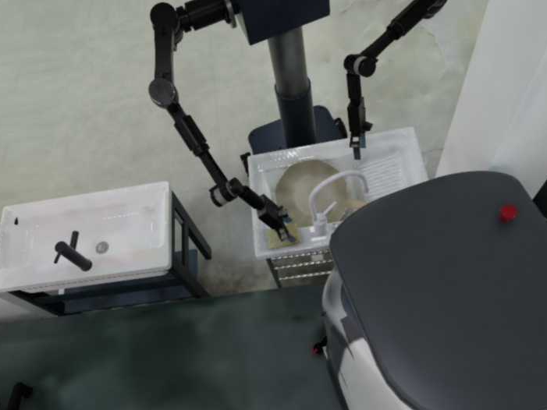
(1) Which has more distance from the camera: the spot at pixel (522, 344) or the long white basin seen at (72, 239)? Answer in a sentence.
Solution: I think the long white basin seen at (72, 239).
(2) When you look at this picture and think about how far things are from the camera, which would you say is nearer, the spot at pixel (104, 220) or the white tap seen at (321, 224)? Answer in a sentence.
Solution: I'd say the white tap seen at (321, 224).
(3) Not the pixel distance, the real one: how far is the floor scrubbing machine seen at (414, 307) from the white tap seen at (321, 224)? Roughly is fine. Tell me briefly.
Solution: 2 feet or so.
